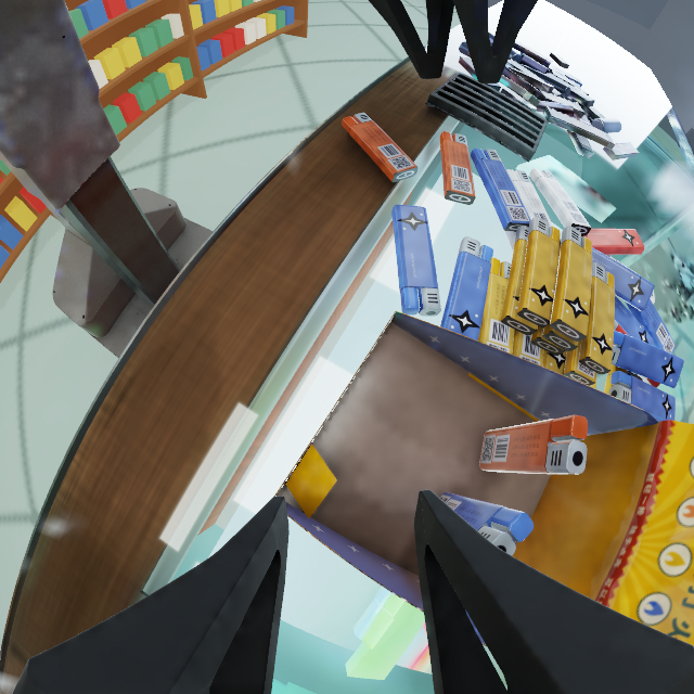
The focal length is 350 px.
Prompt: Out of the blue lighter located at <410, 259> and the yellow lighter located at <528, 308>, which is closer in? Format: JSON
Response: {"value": "yellow lighter"}

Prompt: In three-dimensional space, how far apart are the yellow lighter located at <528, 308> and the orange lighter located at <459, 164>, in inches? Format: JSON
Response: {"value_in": 5.7}

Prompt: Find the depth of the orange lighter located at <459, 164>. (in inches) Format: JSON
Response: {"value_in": 9.9}

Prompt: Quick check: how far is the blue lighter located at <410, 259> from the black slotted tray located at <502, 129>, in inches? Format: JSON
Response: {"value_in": 8.2}

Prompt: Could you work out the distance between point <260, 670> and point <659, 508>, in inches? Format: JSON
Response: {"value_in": 6.4}

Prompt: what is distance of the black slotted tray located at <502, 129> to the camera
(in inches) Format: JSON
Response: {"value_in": 10.9}

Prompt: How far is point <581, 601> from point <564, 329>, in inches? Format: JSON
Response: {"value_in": 7.2}

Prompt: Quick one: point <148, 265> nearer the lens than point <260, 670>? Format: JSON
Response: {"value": false}

